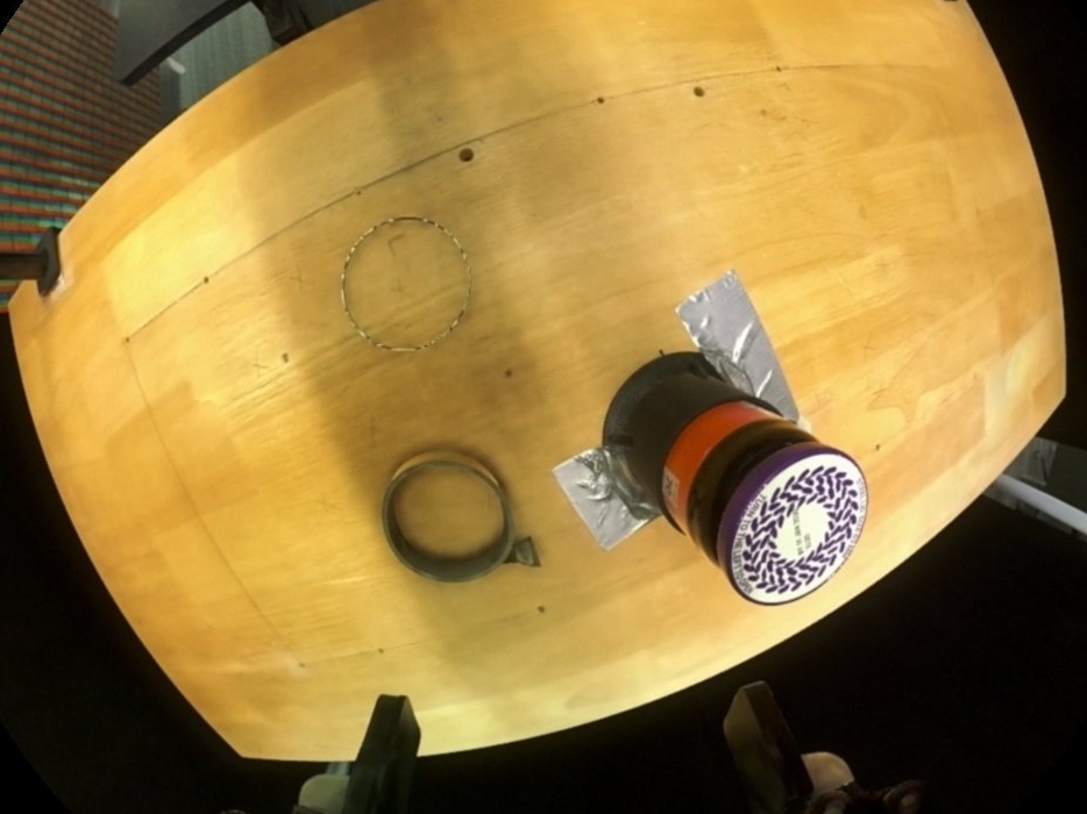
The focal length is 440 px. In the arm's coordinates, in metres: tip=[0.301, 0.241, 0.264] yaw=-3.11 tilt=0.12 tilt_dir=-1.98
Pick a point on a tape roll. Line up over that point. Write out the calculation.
Tape roll: pixel (485, 565)
Where the gripper would land: (542, 476)
Error right in the image ≈ -0.036 m
Error up in the image ≈ -0.054 m
Image right, in the arm's axes = (cos(yaw), sin(yaw)) = (cos(-3.11), sin(-3.11)) = (-1.000, -0.032)
Image up, in the arm's axes = (-sin(yaw), cos(yaw)) = (0.032, -1.000)
Move = error right · image right + error up · image up = -0.036 · (-1.000, -0.032) + (-0.054) · (0.032, -1.000) = (0.034, 0.055) m
New position = tip + move = (0.301, 0.241) + (0.034, 0.055) = (0.335, 0.296) m
Length of the move = √(0.034² + 0.055²) = 0.065 m
Lined up to begin with (within 0.02 m)? 0.065 ≥ 0.02, so no
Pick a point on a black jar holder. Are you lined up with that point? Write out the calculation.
Black jar holder: pixel (634, 428)
Where the gripper would land: (542, 476)
Error right in the image ≈ 0.051 m
Error up in the image ≈ 0.035 m
Image right, in the arm's axes = (cos(yaw), sin(yaw)) = (cos(-3.11), sin(-3.11)) = (-1.000, -0.032)
Image up, in the arm's axes = (-sin(yaw), cos(yaw)) = (0.032, -1.000)
Move = error right · image right + error up · image up = 0.051 · (-1.000, -0.032) + 0.035 · (0.032, -1.000) = (-0.050, -0.037) m
New position = tip + move = (0.301, 0.241) + (-0.050, -0.037) = (0.251, 0.204) m
Length of the move = √((-0.050)² + (-0.037)²) = 0.062 m
Lined up (within 0.02 m)? 0.062 ≥ 0.02, so no
